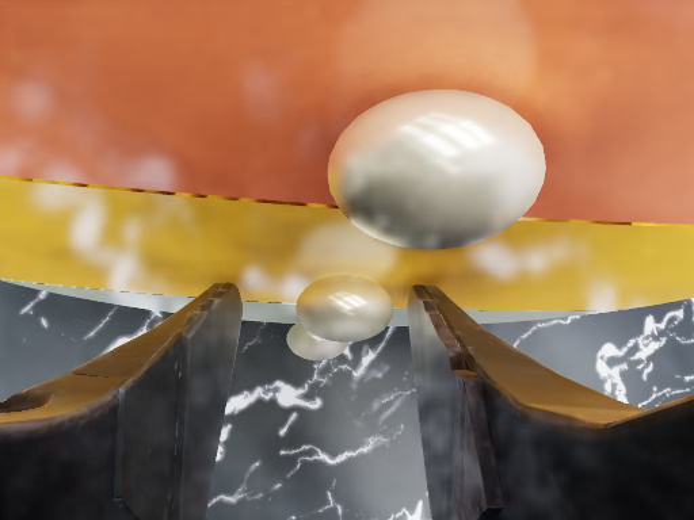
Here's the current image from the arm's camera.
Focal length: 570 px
From where the picture was taken, the spot at (559, 325) is about 11.4 inches away.
In the real scene, the spot at (357, 91) and the spot at (679, 114) are separated by 1.4 inches, point to point.
The z-distance from the camera to the spot at (357, 91) is 2.4 inches.
By my estimate, the spot at (264, 176) is 3.2 inches from the camera.
The range from the camera to the spot at (106, 513) is 3.1 inches.
The estimated depth of the spot at (679, 114) from the camera is 2.5 inches.
